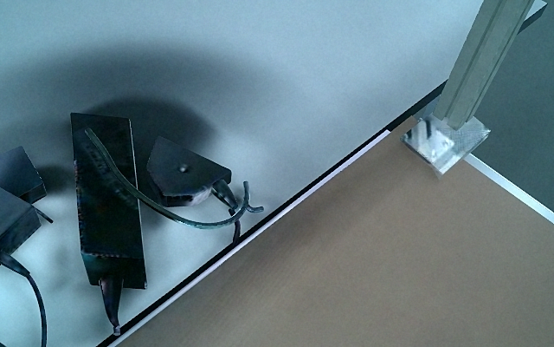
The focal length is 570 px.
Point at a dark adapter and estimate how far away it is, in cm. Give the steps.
Location: (182, 184)
Endpoints: (147, 163), (211, 195)
Span in the image = √((211 − 147)² + (195 − 163)²) = 72 px
Actual span ≈ 7.9 cm
Depth = focal length × actual span ÷ span in the image = 570 × 7.9 ÷ 72 = 62.5 cm
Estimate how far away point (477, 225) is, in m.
0.66
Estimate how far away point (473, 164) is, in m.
0.72
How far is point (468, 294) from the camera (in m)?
0.60
